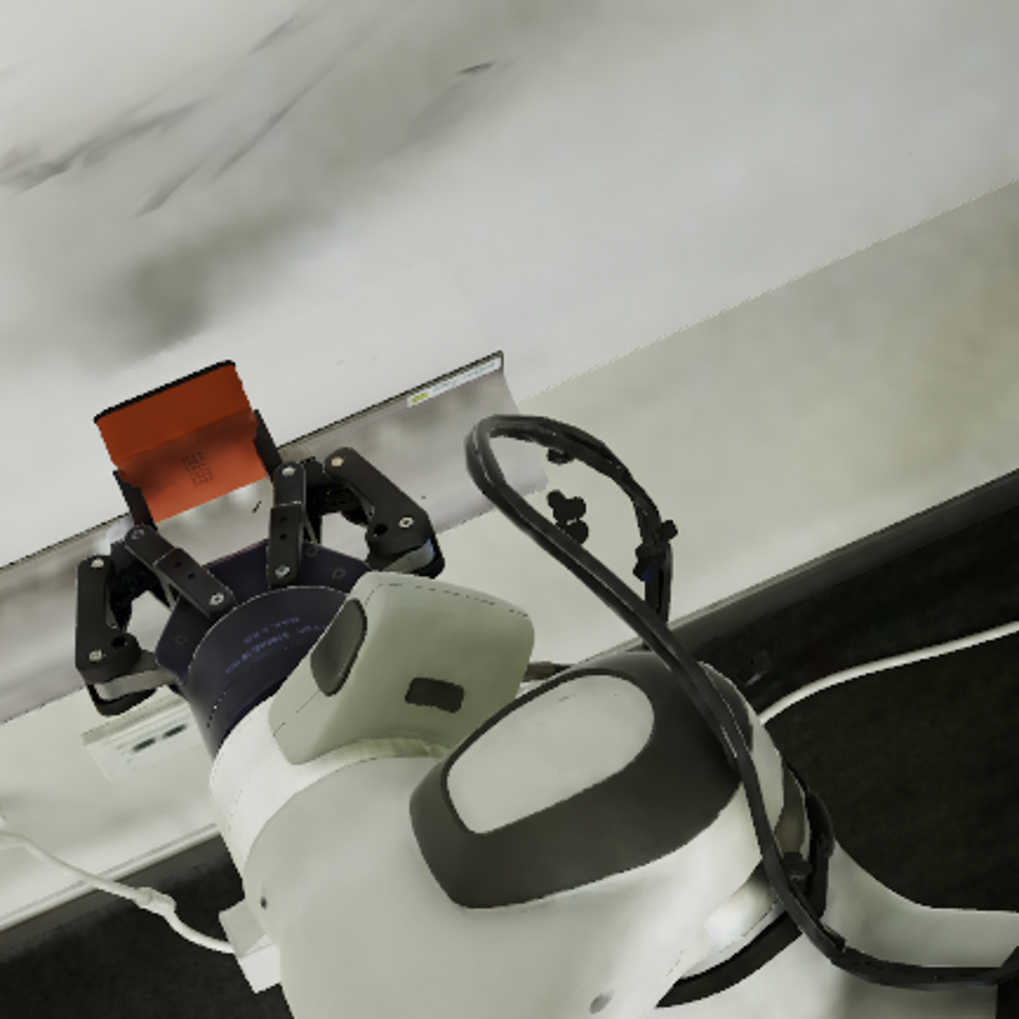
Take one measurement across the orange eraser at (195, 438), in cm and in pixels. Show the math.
Actual span ≈ 5.5 cm
Endpoints: (117, 471), (253, 414)
Span in the image = sqrt((253 - 117)^2 + (471 - 414)^2) = 147 px
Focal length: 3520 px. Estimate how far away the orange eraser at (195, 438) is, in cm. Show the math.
Distance from the camera = focal length * actual span / span in the image = 3520 * 5.5 / 147 = 131.7 cm
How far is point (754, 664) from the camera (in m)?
1.121
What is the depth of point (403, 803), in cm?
114.3
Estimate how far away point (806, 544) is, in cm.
239.2
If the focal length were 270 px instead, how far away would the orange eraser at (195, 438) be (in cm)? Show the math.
Distance from the camera = focal length * actual span / span in the image = 270 * 5.5 / 147 = 10.1 cm
